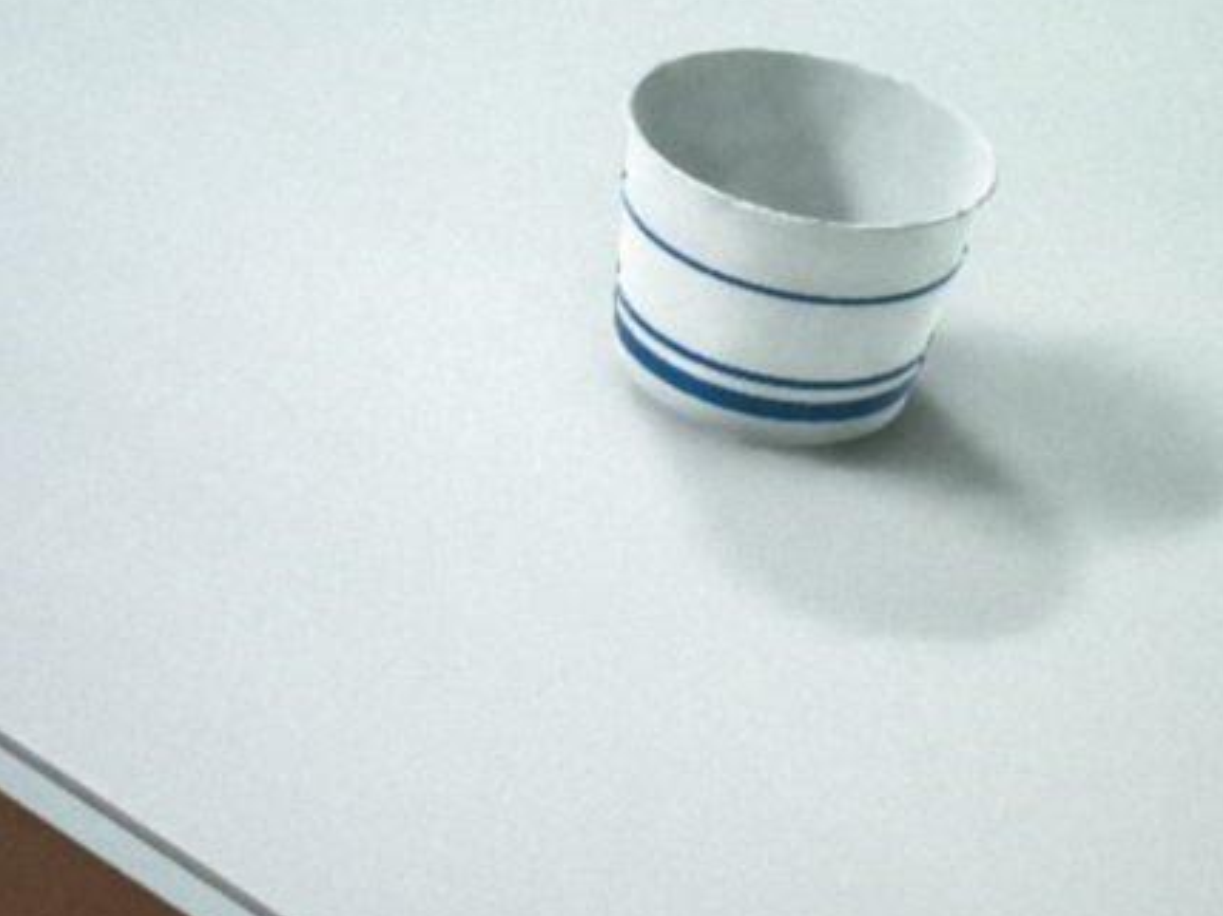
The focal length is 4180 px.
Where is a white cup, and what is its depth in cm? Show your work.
Pixel: (757, 186)
Edge pixels: (623, 191), (943, 298)
Size in the image = √((943 − 623)² + (298 − 191)²) = 337 px
Real size ≈ 6.6 cm
Depth = focal length × real size / size in the image = 4180 × 6.6 / 337 = 81.9 cm
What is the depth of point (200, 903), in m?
0.666
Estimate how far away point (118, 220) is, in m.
0.854
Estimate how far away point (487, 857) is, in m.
0.694
